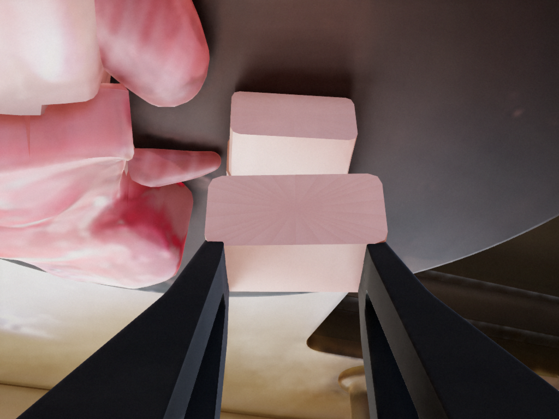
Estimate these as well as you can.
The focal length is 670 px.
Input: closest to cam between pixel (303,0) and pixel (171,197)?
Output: Pixel (303,0)
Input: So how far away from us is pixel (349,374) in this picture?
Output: 18.2in
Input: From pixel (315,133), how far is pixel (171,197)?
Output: 2.6in
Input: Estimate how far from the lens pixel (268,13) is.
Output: 7.5in
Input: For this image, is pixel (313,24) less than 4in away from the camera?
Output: No
